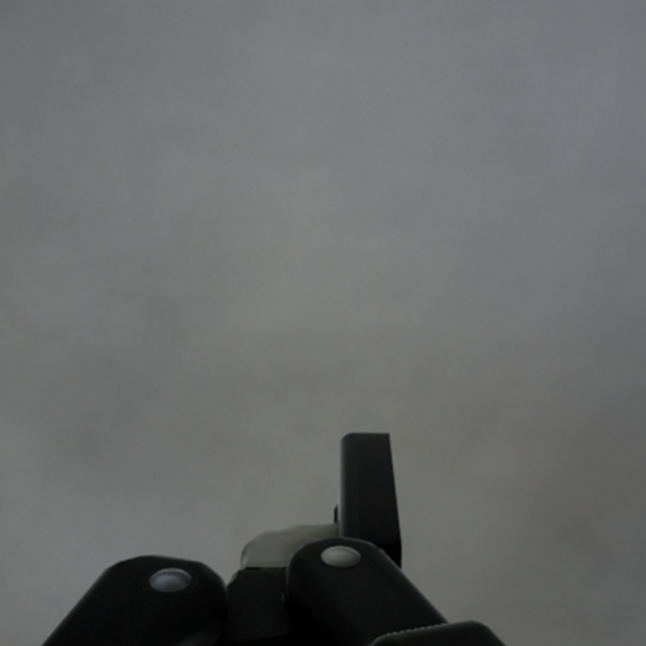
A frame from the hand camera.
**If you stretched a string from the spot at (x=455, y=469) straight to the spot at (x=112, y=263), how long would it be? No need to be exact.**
about 11 cm

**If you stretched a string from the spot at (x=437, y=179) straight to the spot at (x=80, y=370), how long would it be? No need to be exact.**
about 11 cm

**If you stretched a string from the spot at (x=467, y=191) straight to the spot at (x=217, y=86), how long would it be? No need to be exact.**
about 7 cm

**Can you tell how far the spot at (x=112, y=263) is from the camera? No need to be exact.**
about 30 cm

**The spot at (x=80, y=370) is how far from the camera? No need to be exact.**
about 31 cm

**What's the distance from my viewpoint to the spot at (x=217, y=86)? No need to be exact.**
about 29 cm

